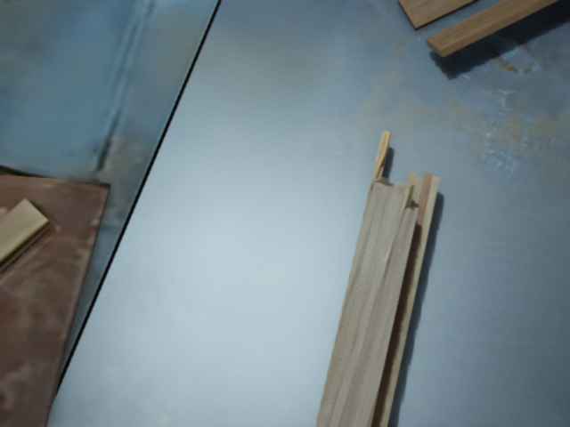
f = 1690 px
(1) How far apart, point to point, are the point at [245, 194] and the point at [444, 23]?
Options: 0.47 m | 0.28 m
Solution: 0.47 m
(2) Q: distance between the point at [52, 268] and the point at [146, 76]?
Options: 0.61 m | 0.38 m | 0.98 m
Solution: 0.38 m
(3) Less than 1 m between the lens and the point at [444, 23]?
Options: Yes | No
Solution: No
(4) What's the distance to the point at [245, 194] from the camera position?
Options: 2.86 m | 1.38 m | 1.98 m | 0.96 m
Solution: 2.86 m
(5) In this picture, how far from the camera is the point at [438, 243]?
Options: 5.79 m | 2.83 m
Solution: 2.83 m
(6) how far away is the point at [173, 128] from the camera in this shot
Options: 5.92 m | 2.90 m | 1.42 m
Solution: 2.90 m
(7) What is the depth value of the point at [260, 417]?
Options: 1.44 m | 2.73 m | 0.76 m | 0.40 m
Solution: 2.73 m
